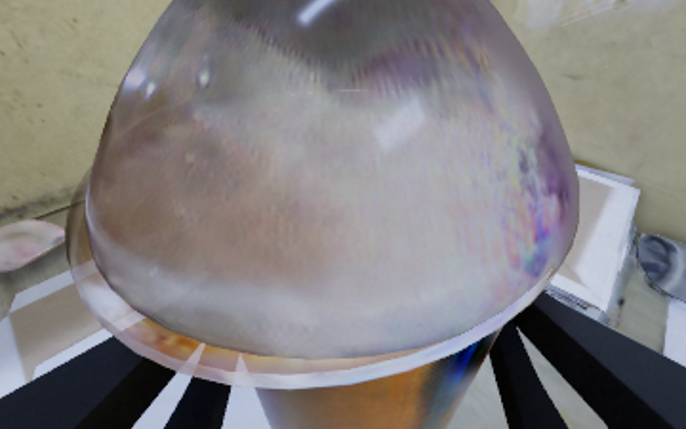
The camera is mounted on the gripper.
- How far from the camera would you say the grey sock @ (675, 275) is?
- around 0.35 metres
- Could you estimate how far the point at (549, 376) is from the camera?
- around 0.29 metres
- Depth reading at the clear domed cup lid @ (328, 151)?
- around 0.04 metres
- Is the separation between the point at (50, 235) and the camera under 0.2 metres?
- no
